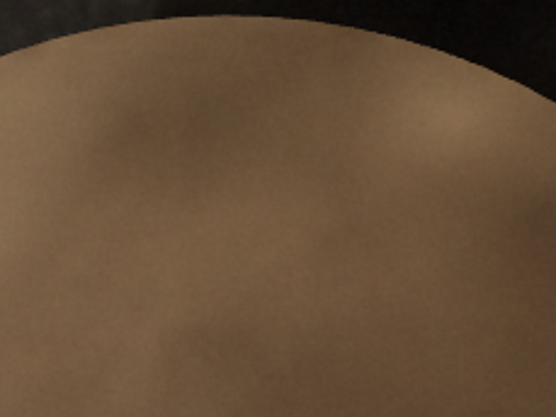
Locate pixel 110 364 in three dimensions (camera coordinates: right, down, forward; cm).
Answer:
(-1.4, 1.3, 9.6)

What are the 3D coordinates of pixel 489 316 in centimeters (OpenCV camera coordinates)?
(1.8, 0.9, 10.0)

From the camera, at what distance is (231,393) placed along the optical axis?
0.10m

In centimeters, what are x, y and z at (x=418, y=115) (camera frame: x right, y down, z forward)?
(1.3, -0.9, 11.2)

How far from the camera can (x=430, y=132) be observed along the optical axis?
0.11 metres

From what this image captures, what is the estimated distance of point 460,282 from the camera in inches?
4.02

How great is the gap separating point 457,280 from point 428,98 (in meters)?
0.02

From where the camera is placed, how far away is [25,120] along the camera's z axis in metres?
0.11

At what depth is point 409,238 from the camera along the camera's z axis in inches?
4.11

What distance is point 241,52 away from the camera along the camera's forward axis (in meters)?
0.12

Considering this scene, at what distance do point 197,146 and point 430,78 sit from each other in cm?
2.3

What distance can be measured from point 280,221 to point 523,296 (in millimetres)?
22

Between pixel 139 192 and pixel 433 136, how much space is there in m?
0.03

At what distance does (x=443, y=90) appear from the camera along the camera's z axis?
0.11 meters

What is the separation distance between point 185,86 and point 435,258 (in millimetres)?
29

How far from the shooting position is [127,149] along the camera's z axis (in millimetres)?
108

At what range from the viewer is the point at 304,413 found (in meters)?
0.10
